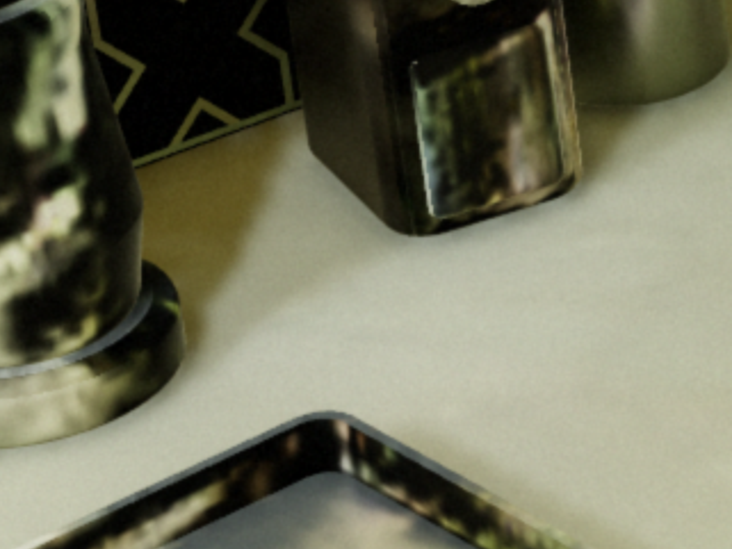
How far does the camera sit from the surface at (678, 258)? Roughly is fine. Spell it out.

two hundred seventy-five centimetres

How far away from the viewer does the surface at (511, 383) sit? Roughly is fine. Spell it out.

two hundred sixty-five centimetres

Tell me the distance from the viewpoint to the surface at (375, 244). Roughly is fine. Spell it out.

two hundred eighty centimetres

